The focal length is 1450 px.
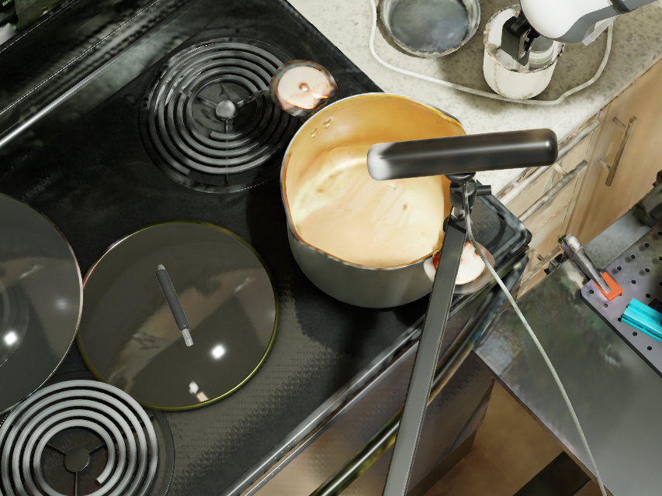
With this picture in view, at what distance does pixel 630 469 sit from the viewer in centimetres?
176.0

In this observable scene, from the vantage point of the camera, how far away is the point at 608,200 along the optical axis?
2.57 meters

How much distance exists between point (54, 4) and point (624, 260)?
786 millimetres

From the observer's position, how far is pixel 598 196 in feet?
8.18

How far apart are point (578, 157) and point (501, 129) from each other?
33.4cm

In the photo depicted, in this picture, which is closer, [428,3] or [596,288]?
[596,288]

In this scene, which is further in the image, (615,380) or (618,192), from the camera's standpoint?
(618,192)

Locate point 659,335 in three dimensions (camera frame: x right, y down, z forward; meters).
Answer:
(0.409, 0.109, 1.802)

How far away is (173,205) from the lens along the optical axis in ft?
5.99

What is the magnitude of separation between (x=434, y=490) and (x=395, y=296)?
39.94 inches

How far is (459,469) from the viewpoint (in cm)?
265.3

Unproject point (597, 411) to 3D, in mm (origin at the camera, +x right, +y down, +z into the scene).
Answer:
(330, 204, 1793)

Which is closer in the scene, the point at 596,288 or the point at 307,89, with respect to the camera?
the point at 307,89

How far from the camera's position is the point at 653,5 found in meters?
1.99

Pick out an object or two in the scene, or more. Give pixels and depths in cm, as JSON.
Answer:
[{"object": "glass lid", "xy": [191, 314], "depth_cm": 172.4}]

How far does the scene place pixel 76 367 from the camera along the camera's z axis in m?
1.74

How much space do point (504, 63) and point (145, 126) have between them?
1.598 ft

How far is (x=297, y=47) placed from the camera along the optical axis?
1921mm
